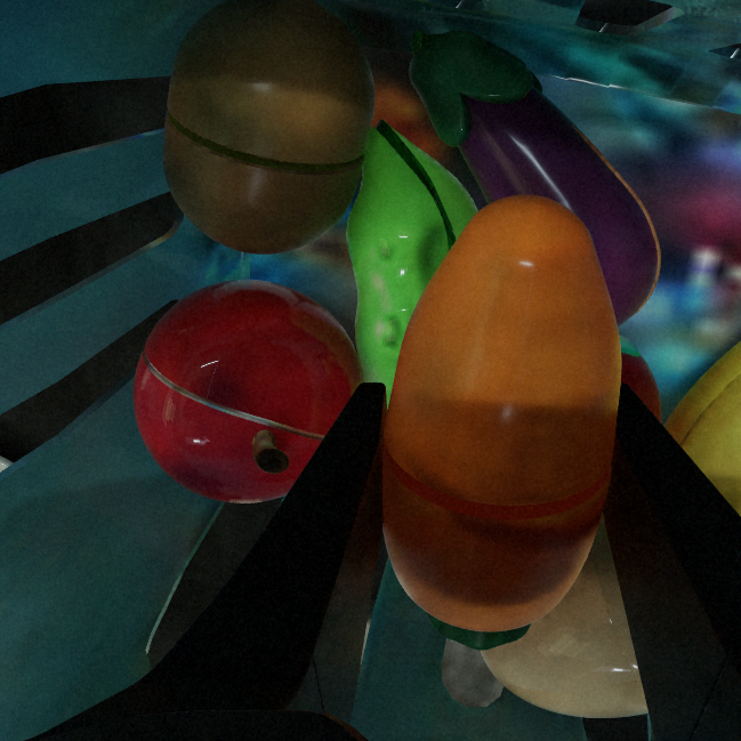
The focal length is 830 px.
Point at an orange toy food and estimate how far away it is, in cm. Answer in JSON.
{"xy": [523, 292], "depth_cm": 9.8}
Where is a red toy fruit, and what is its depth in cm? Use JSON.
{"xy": [250, 363], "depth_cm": 17.9}
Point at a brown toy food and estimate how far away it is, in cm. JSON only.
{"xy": [300, 78], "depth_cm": 16.1}
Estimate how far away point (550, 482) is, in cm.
10.8
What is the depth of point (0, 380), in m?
0.160
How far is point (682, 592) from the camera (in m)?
0.099
